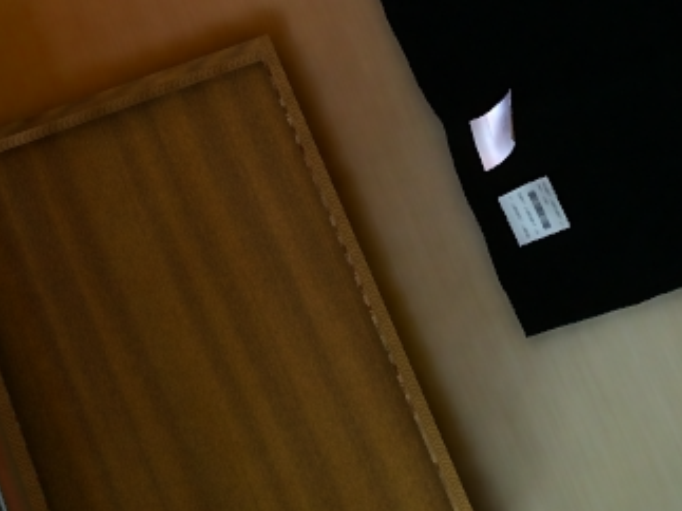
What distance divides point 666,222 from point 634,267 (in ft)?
0.12

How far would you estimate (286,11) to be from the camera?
126.1 cm

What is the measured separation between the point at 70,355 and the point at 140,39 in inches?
8.81

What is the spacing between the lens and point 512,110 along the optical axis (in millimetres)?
1227

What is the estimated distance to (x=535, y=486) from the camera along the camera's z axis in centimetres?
114.8

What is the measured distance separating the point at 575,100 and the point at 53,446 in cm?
40.1

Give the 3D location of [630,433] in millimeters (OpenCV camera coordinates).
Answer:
(180, 111, 1159)

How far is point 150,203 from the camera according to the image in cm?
120.5

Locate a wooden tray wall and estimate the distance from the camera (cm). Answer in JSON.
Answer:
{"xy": [343, 229], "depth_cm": 118.1}

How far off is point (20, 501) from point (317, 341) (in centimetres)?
20.4

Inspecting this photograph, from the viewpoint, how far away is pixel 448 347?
3.870 ft

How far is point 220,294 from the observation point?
3.884 ft

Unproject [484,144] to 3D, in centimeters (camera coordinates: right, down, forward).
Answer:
(9.3, -7.2, 122.0)

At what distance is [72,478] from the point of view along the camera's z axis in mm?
1144

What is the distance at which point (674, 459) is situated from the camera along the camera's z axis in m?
1.15

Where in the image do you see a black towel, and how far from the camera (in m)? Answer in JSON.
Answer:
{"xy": [602, 91], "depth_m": 1.232}
